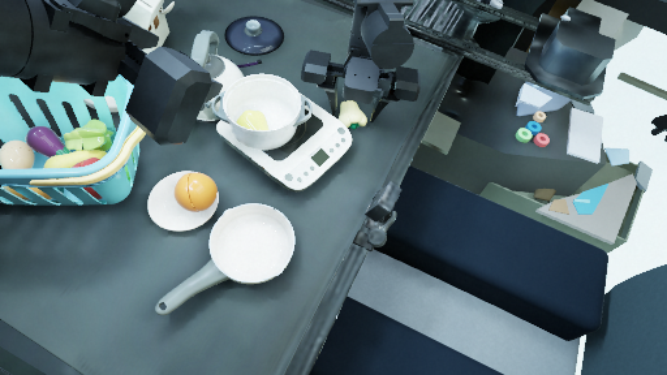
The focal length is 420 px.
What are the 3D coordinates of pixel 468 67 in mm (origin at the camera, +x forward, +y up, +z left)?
(1147, 328, -366)

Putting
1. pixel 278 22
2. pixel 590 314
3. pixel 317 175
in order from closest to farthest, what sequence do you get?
1. pixel 317 175
2. pixel 590 314
3. pixel 278 22

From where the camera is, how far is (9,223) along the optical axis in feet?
1.935

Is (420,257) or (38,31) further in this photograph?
(420,257)

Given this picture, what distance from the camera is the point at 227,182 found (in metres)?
0.658

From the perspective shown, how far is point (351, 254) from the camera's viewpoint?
61.6 centimetres

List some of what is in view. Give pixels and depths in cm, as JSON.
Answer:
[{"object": "white pot", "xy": [236, 100], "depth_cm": 66.9}, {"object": "white frying pan", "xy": [237, 250], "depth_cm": 59.9}, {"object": "light green toy food", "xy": [99, 130], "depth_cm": 61.7}, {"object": "pot lid", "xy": [253, 37], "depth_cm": 82.1}, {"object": "purple toy eggplant", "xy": [47, 136], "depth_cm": 62.3}, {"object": "toy orange", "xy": [199, 190], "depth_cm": 58.2}]

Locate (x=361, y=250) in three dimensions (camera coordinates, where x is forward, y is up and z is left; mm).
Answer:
(621, -93, -41)

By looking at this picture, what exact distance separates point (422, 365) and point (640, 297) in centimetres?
42.0

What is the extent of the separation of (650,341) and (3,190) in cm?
97.6

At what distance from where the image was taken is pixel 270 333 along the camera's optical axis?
0.546 meters

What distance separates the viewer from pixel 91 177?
498 millimetres

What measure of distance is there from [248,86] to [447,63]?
423 millimetres

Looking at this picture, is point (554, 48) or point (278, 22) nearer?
point (554, 48)

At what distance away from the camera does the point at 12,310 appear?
1.738 feet

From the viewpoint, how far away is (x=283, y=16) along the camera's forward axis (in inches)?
34.81

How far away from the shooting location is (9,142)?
610mm

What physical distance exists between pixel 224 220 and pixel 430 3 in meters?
0.699
